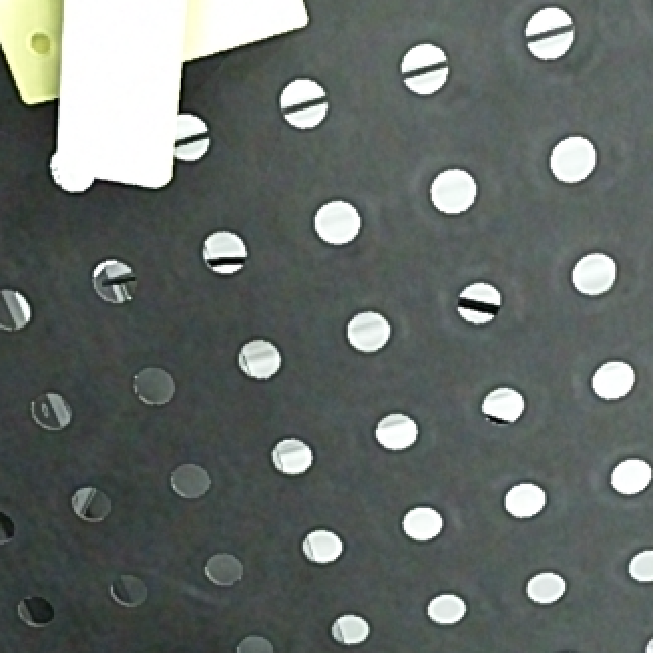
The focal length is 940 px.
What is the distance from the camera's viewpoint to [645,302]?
0.13 metres

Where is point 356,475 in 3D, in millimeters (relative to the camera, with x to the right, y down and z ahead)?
(5, 22, 139)

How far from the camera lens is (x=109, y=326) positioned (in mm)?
134

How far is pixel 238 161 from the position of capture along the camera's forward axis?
12.6 cm

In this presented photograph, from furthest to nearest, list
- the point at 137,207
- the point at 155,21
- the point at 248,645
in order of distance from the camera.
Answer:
the point at 248,645 > the point at 137,207 > the point at 155,21

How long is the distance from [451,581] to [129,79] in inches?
3.44

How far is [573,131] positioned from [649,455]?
49mm

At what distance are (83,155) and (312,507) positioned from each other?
62 millimetres

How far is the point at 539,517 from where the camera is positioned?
0.457 feet

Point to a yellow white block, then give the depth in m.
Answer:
(109, 127), 0.107 m

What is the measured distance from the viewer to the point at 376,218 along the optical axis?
0.416ft

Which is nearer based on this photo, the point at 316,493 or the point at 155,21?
the point at 155,21

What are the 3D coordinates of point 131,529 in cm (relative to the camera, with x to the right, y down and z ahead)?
(-3.0, 3.1, 14.4)

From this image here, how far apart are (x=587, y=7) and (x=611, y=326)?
0.137 ft

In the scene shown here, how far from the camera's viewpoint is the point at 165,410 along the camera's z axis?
0.14 meters

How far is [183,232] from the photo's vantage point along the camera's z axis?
0.424 ft

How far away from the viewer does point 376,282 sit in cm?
13.0

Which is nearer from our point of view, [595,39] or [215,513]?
[595,39]
